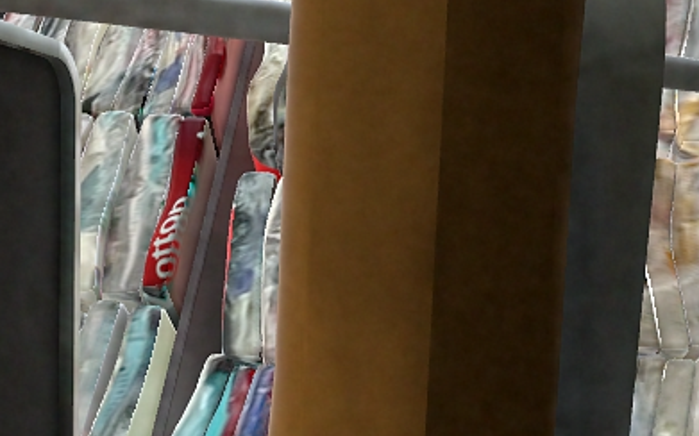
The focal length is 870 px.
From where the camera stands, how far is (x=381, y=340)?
61 millimetres

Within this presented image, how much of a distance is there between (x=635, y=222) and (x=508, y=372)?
0.284 feet

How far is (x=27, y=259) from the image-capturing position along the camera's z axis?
476 millimetres

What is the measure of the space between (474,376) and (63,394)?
1.641 ft

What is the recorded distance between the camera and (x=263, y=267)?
0.946m

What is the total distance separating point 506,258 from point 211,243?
1016mm

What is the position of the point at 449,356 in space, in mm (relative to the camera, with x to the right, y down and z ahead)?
(7, 10, 60)

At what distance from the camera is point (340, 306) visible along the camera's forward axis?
0.062 metres

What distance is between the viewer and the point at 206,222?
1.066 m

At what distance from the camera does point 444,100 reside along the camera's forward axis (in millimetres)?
60

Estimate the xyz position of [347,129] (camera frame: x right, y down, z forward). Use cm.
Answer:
(0.0, -0.6, 6.3)

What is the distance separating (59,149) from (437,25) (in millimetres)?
481

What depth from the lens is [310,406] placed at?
6.3 cm

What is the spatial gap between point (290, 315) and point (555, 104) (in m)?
0.026

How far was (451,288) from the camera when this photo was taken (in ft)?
0.198

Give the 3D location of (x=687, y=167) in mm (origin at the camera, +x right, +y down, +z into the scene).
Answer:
(402, -61, 1001)

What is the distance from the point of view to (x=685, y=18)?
114.7 centimetres

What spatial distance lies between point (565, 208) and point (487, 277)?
1.2 centimetres
